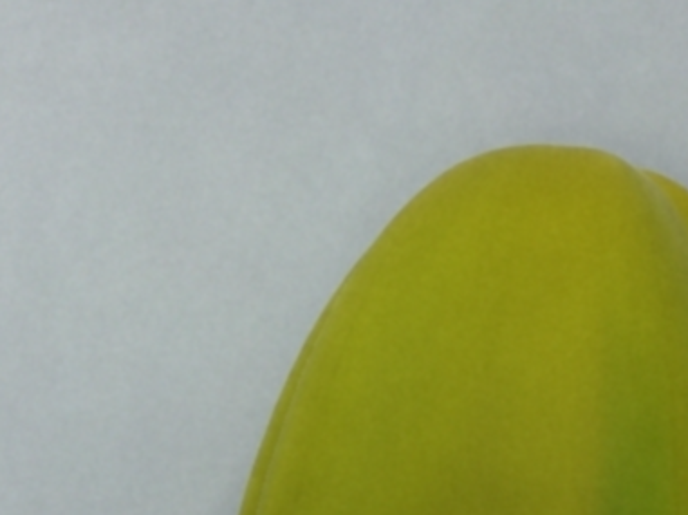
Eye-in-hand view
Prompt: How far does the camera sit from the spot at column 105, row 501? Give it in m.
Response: 0.174 meters

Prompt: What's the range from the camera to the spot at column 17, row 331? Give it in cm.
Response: 19.1 centimeters

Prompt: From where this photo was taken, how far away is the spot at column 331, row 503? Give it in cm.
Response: 8.7 centimeters

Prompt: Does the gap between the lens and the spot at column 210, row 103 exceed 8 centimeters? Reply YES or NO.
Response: YES

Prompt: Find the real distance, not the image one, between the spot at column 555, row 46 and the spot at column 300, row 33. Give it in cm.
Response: 4.5 centimeters

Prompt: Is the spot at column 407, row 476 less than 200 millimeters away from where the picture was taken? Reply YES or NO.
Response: YES

